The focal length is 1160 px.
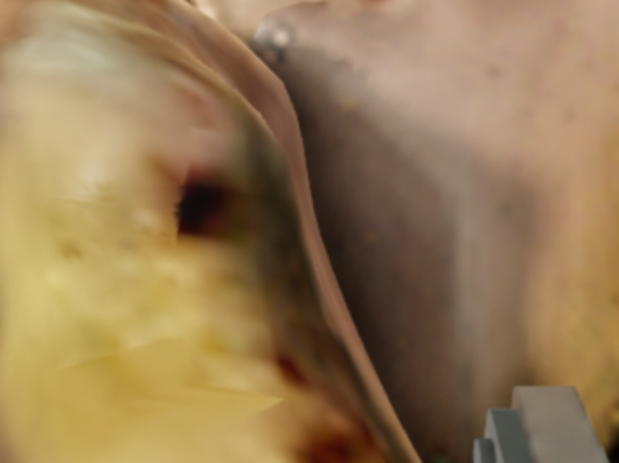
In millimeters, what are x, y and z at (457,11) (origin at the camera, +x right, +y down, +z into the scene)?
(15, -22, 116)

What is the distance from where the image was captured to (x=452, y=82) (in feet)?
0.379

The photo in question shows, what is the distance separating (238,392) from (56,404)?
0.039ft

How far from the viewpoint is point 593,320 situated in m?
0.114

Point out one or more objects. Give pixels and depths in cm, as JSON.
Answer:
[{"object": "meat slice", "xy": [208, 339], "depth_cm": 7.5}]

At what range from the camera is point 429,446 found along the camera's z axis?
0.373 ft

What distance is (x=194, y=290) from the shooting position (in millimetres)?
73

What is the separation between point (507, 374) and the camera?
113 millimetres

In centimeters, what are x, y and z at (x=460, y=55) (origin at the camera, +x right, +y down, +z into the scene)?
(1.5, -1.8, 11.6)

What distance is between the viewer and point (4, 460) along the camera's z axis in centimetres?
7.5

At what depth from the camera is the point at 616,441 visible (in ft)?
0.378

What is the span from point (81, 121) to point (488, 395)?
0.061 m

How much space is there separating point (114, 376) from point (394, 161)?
4.9 centimetres

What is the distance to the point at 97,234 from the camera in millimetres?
69
